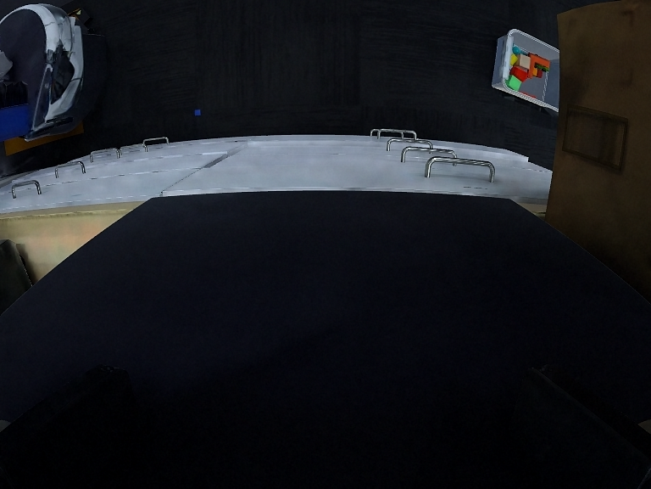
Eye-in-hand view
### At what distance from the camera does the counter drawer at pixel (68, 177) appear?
507 mm

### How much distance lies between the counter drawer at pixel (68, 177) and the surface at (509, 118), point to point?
1451 mm

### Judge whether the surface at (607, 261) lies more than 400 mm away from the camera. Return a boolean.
False

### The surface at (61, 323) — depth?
85 mm

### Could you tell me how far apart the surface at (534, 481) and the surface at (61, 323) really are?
154 mm

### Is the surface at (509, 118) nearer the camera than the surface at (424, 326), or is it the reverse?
The surface at (424, 326)

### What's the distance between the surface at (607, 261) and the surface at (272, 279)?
232 mm

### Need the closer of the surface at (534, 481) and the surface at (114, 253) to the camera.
The surface at (534, 481)

